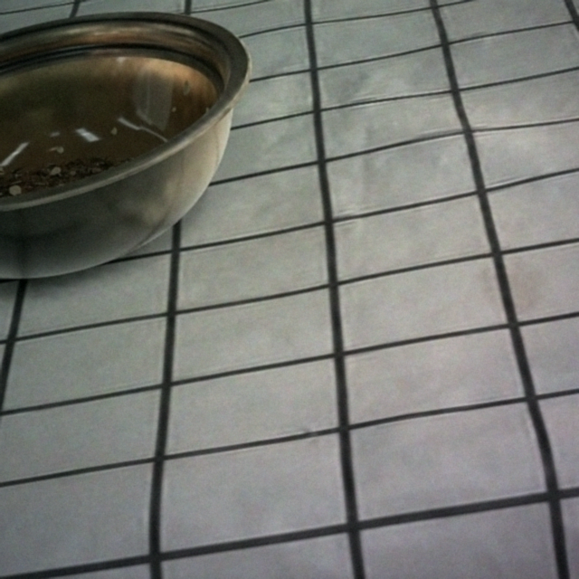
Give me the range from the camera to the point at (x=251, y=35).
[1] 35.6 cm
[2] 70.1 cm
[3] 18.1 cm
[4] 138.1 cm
2
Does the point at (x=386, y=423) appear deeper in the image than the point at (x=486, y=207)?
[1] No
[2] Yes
1
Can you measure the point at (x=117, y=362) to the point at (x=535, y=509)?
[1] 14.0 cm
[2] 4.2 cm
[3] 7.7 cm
1
